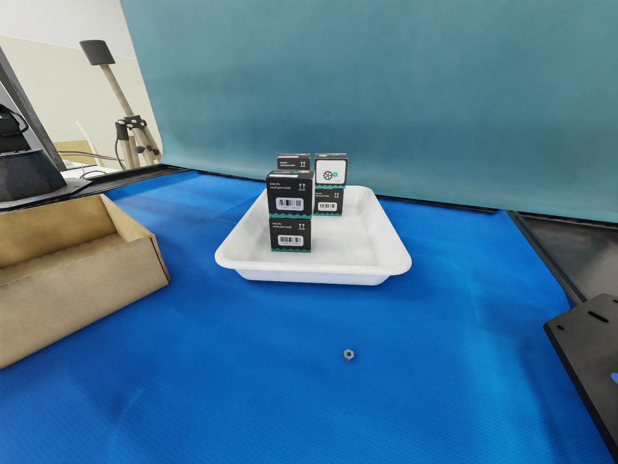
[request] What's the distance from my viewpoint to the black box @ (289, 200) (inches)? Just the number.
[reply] 11.2
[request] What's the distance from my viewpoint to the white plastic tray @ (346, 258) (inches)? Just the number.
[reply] 12.1
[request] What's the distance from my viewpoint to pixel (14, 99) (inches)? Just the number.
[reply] 28.4
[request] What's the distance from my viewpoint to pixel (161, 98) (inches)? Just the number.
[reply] 27.7
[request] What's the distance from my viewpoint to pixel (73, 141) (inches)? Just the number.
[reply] 52.8
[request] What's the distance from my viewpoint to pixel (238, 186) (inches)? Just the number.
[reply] 24.5
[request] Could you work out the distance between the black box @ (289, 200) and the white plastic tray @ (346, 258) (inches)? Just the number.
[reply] 4.4
